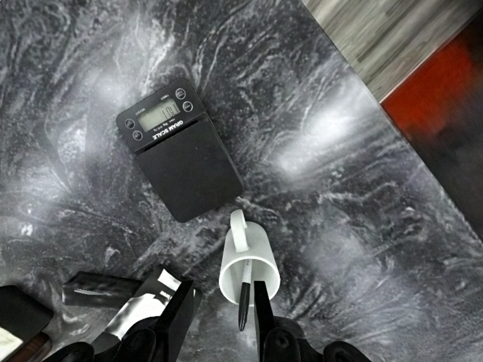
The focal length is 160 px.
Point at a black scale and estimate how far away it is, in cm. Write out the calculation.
Location: (160, 139)
Edges: (149, 96), (210, 210)
Span in the image = √((210 - 149)² + (210 - 96)²) = 129 px
True span ≈ 19.4 cm
Distance = focal length · true span / span in the image = 160 · 19.4 / 129 = 24.1 cm
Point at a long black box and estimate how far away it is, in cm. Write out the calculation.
Location: (75, 291)
Edges: (62, 286), (131, 295)
Span in the image = √((131 - 62)² + (295 - 286)²) = 70 px
True span ≈ 12.3 cm
Distance = focal length · true span / span in the image = 160 · 12.3 / 70 = 28.1 cm
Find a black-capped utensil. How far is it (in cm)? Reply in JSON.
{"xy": [241, 323], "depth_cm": 19.4}
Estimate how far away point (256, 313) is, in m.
0.074
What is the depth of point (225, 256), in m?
0.224
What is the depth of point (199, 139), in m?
0.229
